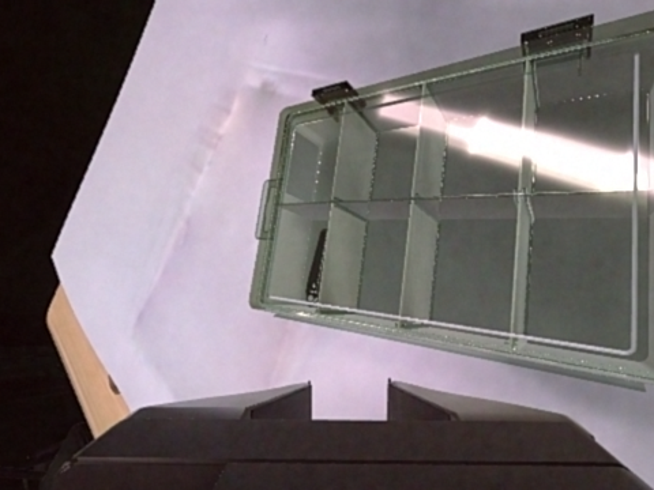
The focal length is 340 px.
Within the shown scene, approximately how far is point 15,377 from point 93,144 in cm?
78.8

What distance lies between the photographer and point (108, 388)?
0.422 metres

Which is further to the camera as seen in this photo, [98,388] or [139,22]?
[139,22]

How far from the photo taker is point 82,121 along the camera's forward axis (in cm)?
108.1

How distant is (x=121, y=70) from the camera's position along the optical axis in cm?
112.2

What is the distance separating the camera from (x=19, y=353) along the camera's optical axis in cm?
117.4

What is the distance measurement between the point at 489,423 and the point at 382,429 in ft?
0.048

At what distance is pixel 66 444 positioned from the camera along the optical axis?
0.886 m

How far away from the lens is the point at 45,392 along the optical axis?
133.6 centimetres

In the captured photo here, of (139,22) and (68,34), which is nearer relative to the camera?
(68,34)

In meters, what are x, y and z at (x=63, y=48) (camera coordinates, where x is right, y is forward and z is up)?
(-0.742, 1.020, 0.561)

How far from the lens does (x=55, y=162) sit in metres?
1.092

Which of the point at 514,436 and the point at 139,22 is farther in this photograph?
the point at 139,22

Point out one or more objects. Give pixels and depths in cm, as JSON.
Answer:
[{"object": "plastic organizer box", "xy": [587, 237], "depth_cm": 11.9}]

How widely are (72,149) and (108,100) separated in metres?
0.191

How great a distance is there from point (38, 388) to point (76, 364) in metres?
1.176

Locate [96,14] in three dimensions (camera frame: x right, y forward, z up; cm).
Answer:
(-65.1, 101.8, 66.0)

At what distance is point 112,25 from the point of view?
105.2cm
